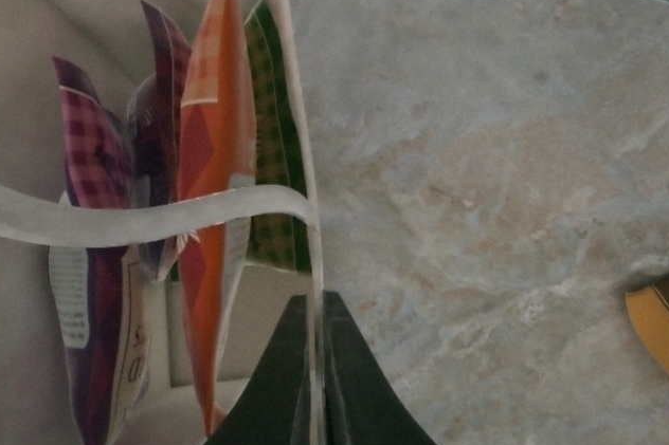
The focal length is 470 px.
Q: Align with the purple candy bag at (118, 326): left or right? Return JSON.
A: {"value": "left"}
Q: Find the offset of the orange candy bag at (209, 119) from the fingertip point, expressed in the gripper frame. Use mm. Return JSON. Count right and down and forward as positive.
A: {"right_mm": -30, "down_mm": -20, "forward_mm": 53}
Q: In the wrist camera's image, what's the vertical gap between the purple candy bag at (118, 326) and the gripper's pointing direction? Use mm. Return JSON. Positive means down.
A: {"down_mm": 60}
